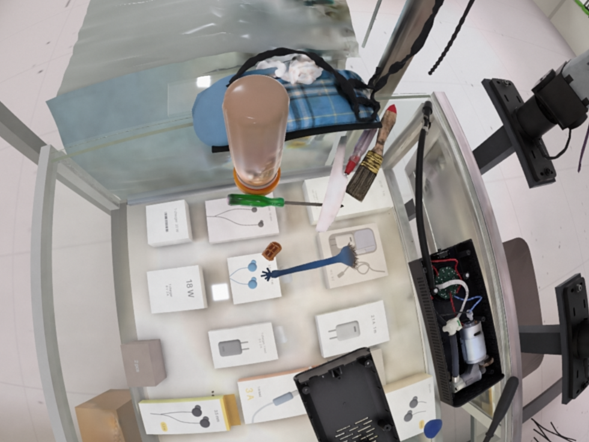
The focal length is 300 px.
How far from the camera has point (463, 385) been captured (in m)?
0.27

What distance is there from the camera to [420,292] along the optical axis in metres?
0.31

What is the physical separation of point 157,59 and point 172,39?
0.196 ft

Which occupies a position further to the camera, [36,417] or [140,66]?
[36,417]

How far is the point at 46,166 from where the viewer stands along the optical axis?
31.3 centimetres

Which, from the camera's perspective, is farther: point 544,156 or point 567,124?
point 544,156

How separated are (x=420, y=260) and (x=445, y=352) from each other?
12.7 centimetres

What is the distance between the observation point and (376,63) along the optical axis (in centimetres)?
137.9

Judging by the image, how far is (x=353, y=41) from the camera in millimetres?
483

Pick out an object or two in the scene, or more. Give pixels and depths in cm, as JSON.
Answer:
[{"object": "blue plaid bag", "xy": [320, 113], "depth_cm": 32.1}, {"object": "black plastic case", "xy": [349, 393], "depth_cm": 28.8}, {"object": "black hose", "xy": [420, 230], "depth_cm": 31.8}, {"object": "bottle", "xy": [261, 127], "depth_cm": 20.2}, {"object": "paintbrush", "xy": [375, 160], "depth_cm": 35.2}, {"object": "white plastic knife", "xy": [337, 193], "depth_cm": 33.6}]

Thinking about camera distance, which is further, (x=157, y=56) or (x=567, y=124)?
(x=157, y=56)

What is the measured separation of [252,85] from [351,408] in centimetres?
33.0

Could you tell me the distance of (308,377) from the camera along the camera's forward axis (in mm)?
270

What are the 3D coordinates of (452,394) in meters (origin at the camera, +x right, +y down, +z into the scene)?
(0.187, 0.201, 0.276)

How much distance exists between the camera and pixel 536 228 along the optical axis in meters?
1.24

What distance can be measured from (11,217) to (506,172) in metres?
2.47

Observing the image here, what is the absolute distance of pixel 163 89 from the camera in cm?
43.6

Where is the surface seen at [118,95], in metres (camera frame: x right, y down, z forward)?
(-0.295, -0.213, 0.414)
